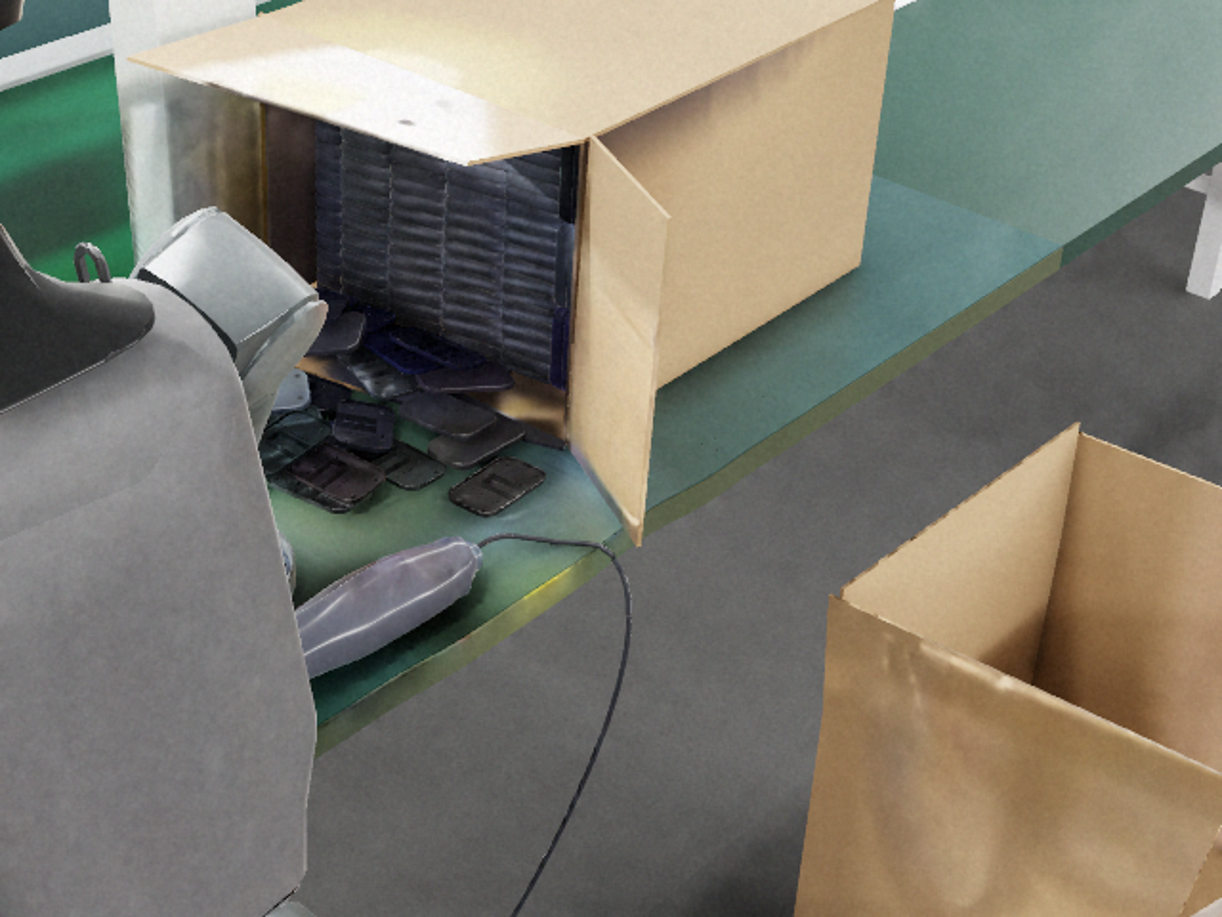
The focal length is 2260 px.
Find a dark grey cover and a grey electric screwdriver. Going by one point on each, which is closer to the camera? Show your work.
Dark grey cover: pixel (455, 417), depth ≈ 157.4 cm
Grey electric screwdriver: pixel (426, 591), depth ≈ 136.9 cm
Comparison: 136.9 < 157.4
Answer: grey electric screwdriver
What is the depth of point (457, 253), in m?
1.62
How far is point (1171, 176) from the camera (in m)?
2.02
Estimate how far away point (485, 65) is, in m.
1.54
